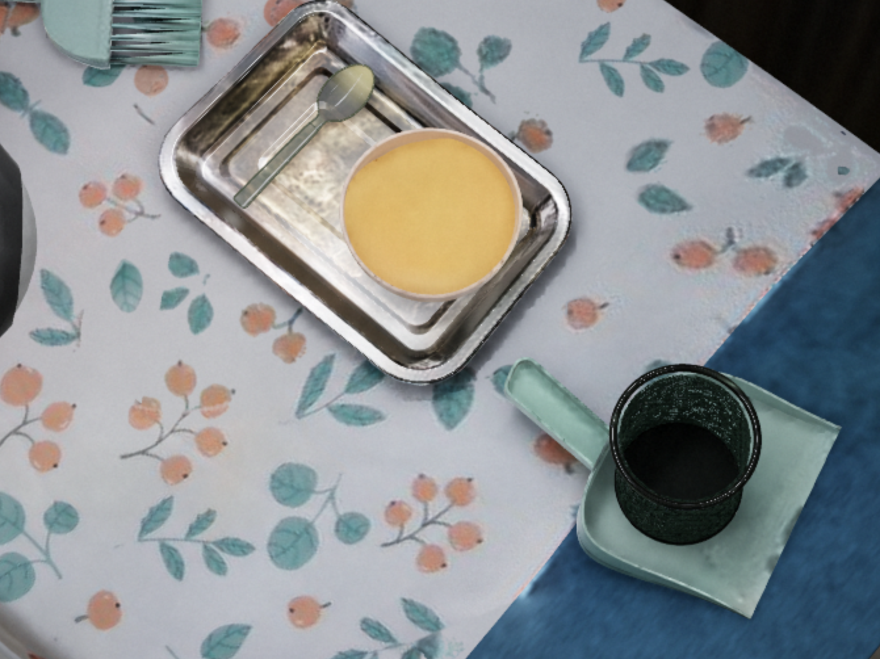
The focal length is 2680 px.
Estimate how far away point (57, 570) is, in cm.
171.7
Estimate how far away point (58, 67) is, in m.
1.835
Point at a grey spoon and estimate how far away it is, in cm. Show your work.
Location: (351, 84)
Endpoints: (236, 202), (370, 68)
Apparent size = sqrt((370 - 236)^2 + (202 - 68)^2) = 190 px
Actual size: about 13.1 cm
Depth = focal length * actual size / apparent size = 2680 * 13.1 / 190 = 184.8 cm
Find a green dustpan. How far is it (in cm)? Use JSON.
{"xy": [600, 527], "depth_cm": 172.8}
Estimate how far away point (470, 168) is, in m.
1.762
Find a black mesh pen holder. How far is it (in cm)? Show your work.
Location: (670, 478)
Endpoints: (612, 454), (760, 454)
Apparent size = 760 - 612 = 148 px
Actual size: about 9.1 cm
Depth = focal length * actual size / apparent size = 2680 * 9.1 / 148 = 164.8 cm
